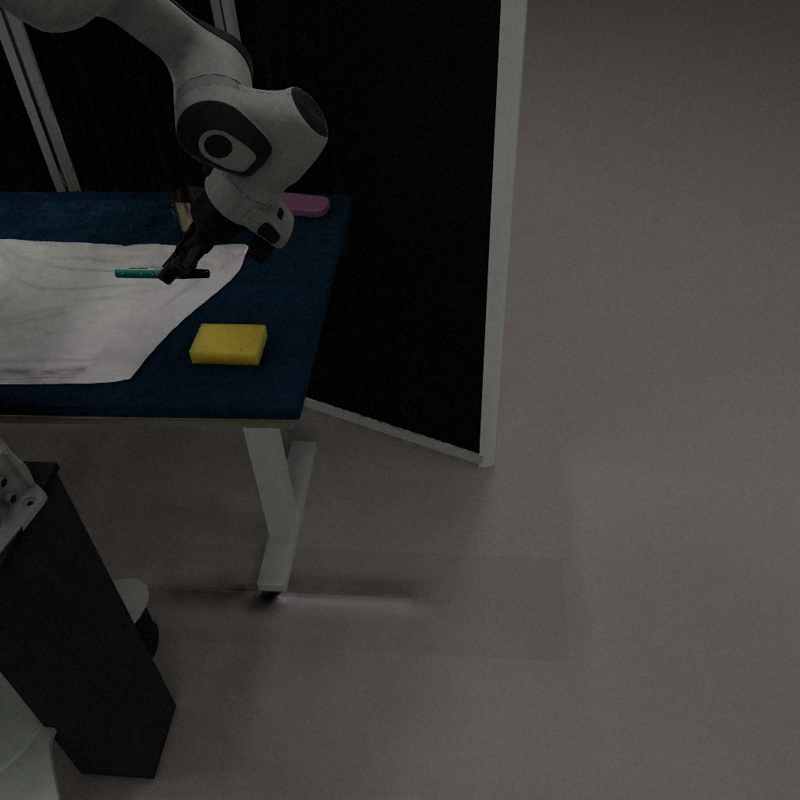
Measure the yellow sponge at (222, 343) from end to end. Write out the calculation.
Real size ≈ 10.7 cm
Edge pixels: (193, 343), (264, 344)
Size in the image = √((264 - 193)² + (344 - 343)²) = 71 px
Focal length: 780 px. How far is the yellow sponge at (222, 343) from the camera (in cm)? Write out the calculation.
Distance = focal length · real size / size in the image = 780 · 10.7 / 71 = 117.5 cm
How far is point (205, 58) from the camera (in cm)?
92.4
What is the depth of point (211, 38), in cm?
94.0
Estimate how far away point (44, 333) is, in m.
1.249
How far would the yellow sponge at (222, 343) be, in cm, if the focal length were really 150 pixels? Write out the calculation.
Distance = focal length · real size / size in the image = 150 · 10.7 / 71 = 22.6 cm
